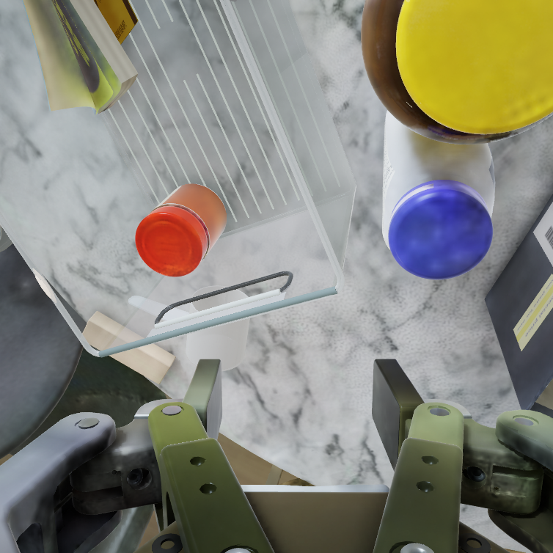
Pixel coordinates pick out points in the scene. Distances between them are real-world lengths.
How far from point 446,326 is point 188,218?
0.201 meters

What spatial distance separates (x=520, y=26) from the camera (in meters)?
0.142

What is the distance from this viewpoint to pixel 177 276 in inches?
13.01

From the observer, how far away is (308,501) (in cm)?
9.6

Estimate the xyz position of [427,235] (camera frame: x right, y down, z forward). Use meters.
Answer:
(0.059, -0.016, 0.203)

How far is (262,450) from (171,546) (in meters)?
0.411

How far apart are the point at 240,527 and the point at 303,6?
0.289 m

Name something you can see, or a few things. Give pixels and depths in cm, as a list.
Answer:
- book [86, 40]: 21.1 cm

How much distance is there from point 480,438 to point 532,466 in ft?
0.040

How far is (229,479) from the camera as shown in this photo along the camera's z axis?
0.304ft

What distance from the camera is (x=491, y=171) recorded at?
218mm

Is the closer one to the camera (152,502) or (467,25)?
(152,502)

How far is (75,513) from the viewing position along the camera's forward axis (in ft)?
0.405

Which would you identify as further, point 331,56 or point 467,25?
point 331,56

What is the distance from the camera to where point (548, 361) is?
0.823 feet

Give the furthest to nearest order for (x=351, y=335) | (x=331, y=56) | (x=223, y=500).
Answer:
(x=351, y=335), (x=331, y=56), (x=223, y=500)

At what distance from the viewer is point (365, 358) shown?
405 mm

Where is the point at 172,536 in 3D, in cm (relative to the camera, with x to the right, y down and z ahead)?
(-1.7, 4.3, 8.7)
